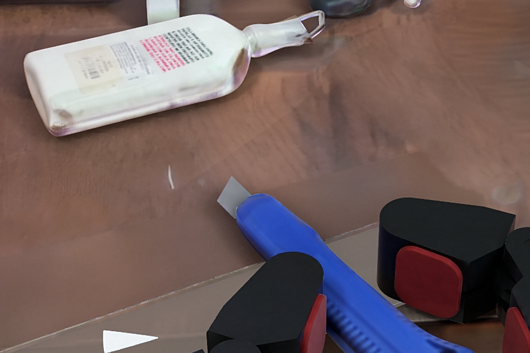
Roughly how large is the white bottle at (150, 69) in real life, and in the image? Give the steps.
Physical size ≈ 10.9 cm
Opposite edges: (31, 97), (250, 46)
Size in pixels = √((250 - 31)² + (97 - 46)²) = 225 px
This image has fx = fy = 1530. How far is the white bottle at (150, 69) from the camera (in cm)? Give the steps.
Depth = focal length · physical size / size in pixels = 1530 · 10.9 / 225 = 74.1 cm
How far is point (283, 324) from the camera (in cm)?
60.0
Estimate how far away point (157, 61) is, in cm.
73.6
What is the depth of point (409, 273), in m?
0.642
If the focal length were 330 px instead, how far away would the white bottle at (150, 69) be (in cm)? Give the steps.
Depth = focal length · physical size / size in pixels = 330 · 10.9 / 225 = 16.0 cm
